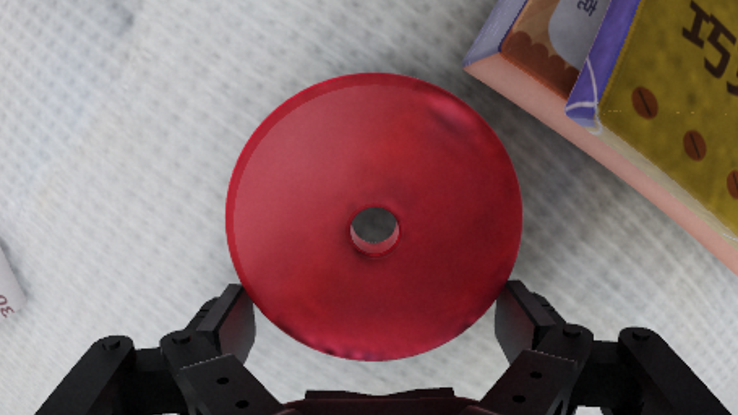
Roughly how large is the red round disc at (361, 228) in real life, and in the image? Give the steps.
Physical span ≈ 9.2 cm
Edge pixels: (270, 320), (477, 113)
Apparent span = sqrt((477 - 270)^2 + (320 - 113)^2) = 293 px
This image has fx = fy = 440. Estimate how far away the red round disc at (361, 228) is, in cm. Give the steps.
Distance from the camera = focal length * physical span / apparent span = 440 * 9.2 / 293 = 13.8 cm
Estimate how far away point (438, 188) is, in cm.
13.0
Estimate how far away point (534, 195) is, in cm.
17.4
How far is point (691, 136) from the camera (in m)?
0.096
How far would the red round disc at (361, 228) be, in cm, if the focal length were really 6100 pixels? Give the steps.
Distance from the camera = focal length * physical span / apparent span = 6100 * 9.2 / 293 = 191.5 cm
